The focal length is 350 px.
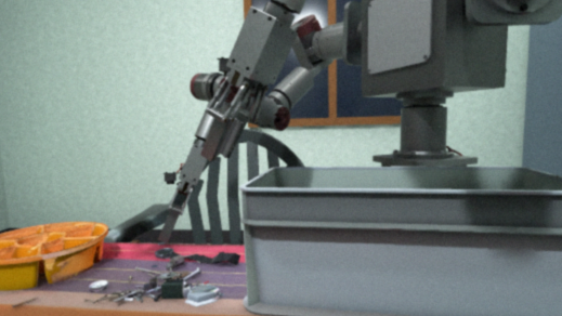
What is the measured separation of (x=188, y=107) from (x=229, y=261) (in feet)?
6.928

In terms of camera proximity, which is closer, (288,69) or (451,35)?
(451,35)

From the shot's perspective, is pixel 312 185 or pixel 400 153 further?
pixel 400 153

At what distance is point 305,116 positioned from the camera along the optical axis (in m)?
2.463

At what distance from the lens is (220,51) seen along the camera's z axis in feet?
8.201

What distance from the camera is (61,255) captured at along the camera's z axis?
569 mm

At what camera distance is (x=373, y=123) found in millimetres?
2381

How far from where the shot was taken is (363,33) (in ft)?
2.892

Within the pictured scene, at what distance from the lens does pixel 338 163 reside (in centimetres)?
247.9

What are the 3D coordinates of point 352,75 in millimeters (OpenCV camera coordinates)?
(491, -568, 2396)

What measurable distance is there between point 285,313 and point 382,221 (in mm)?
175

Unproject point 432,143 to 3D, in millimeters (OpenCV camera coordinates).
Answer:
(335, -32, 767)

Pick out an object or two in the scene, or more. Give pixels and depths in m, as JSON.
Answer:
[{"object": "dark grey wristwatch", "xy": [229, 258], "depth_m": 0.620}, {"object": "shiny silver metal plate", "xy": [204, 297], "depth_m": 0.495}, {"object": "grey plastic bin", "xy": [552, 259], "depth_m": 0.397}, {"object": "orange divided tray", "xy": [0, 273], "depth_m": 0.540}]

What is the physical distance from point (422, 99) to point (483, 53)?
0.461ft

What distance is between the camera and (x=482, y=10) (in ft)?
1.876

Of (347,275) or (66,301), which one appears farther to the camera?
(66,301)

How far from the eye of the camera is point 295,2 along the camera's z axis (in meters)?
0.445

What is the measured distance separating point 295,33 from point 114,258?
0.538 meters
